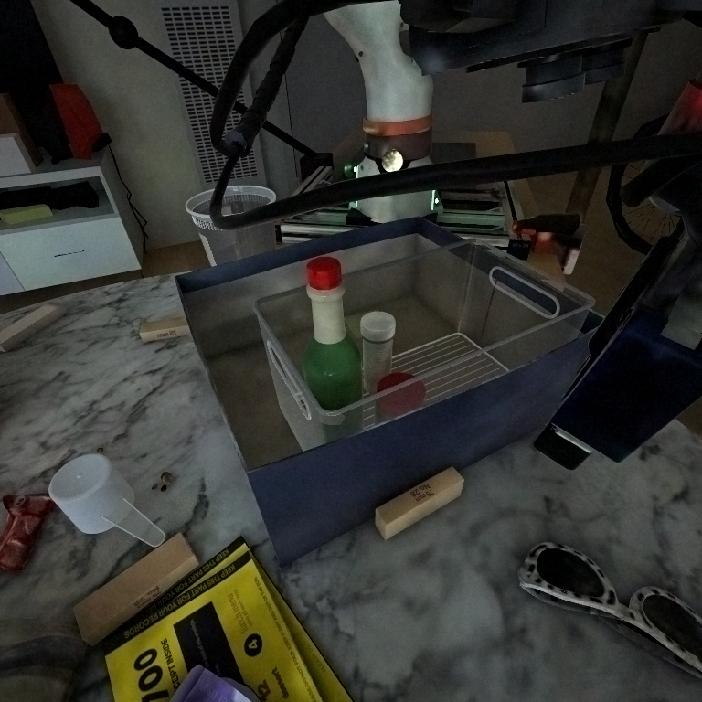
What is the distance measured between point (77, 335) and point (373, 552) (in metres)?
0.482

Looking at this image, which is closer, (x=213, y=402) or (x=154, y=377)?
(x=213, y=402)

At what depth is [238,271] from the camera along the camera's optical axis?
430 mm

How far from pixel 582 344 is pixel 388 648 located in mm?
262

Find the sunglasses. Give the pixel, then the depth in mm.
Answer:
[572,574], 267 mm

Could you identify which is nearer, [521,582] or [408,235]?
[521,582]

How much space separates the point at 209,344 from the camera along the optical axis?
1.531 ft

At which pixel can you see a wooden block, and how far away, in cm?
(91, 622), 25.5 cm

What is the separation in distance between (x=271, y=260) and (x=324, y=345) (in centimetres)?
18.8

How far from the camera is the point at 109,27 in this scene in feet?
2.625

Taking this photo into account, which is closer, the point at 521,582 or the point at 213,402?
the point at 521,582

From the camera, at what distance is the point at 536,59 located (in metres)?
0.120

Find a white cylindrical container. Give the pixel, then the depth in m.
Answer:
(379, 368), 0.392 m

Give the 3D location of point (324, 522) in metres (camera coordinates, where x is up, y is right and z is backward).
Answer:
(-0.124, -0.019, -0.285)

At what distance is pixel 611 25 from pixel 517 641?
12.31 inches

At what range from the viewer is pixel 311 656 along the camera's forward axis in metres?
0.249

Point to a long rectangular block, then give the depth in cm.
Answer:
(12, 332), 51.6 cm

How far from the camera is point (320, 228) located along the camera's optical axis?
0.761 meters

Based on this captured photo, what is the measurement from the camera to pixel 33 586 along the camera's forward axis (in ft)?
0.946

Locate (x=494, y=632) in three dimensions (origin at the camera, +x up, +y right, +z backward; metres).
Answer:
(-0.184, 0.094, -0.258)

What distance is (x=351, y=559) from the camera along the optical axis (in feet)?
0.969

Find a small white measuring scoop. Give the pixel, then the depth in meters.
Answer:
(98, 504), 0.301 meters
